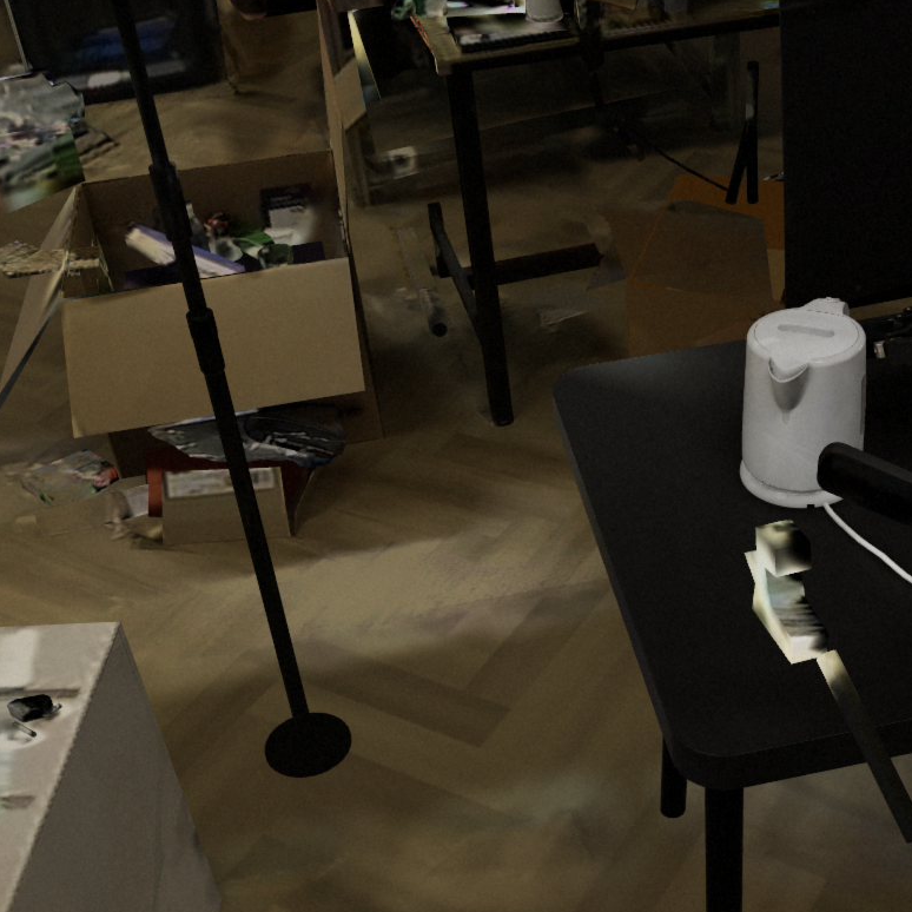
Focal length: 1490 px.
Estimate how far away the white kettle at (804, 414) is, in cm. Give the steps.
Physical size: about 19.9 cm
Edges: (804, 305), (804, 492)
Size in the image = 492 - 305 = 187 px
Depth = focal length * physical size / size in the image = 1490 * 19.9 / 187 = 158.6 cm
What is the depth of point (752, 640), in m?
1.46
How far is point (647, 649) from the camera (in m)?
1.46
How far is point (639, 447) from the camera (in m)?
1.72
